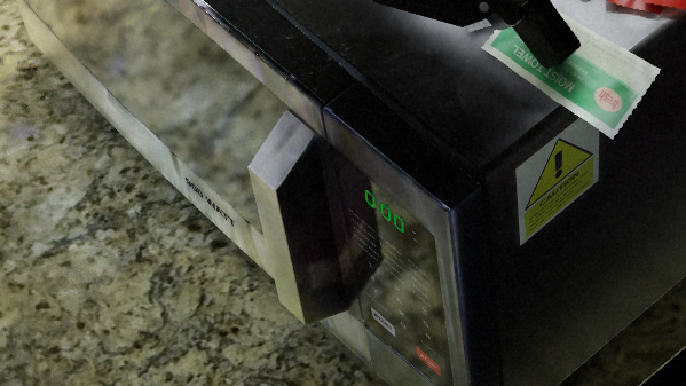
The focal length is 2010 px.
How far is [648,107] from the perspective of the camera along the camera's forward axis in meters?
1.094

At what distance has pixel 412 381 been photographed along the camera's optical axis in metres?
1.213

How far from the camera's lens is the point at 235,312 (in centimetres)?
132.3

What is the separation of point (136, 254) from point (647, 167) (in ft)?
1.263

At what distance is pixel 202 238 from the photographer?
1.360 meters

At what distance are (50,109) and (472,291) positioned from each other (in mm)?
472

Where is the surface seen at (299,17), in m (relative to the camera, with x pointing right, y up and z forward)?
(-0.023, 0.095, 1.084)

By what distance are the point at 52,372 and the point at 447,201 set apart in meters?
0.405

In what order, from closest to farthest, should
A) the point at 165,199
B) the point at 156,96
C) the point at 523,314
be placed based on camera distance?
the point at 523,314 → the point at 156,96 → the point at 165,199

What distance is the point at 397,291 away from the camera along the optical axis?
1.133m

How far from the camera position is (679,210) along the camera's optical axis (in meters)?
1.208

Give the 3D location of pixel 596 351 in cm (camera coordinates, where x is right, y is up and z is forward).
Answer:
(15.8, -9.8, 125.1)

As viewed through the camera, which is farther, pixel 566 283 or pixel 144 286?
pixel 144 286

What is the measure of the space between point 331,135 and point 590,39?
0.475 ft

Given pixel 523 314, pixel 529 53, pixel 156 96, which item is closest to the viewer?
pixel 529 53

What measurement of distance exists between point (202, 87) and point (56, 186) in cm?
25.6

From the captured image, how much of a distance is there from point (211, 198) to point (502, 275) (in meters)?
0.275

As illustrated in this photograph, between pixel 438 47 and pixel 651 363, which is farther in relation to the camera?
pixel 651 363

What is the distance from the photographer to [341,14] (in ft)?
3.550

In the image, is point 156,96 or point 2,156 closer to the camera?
point 156,96

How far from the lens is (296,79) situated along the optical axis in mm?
1058

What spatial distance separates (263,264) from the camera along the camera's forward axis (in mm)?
1302

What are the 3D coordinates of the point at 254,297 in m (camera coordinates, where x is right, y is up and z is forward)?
(-0.058, -0.069, 1.328)
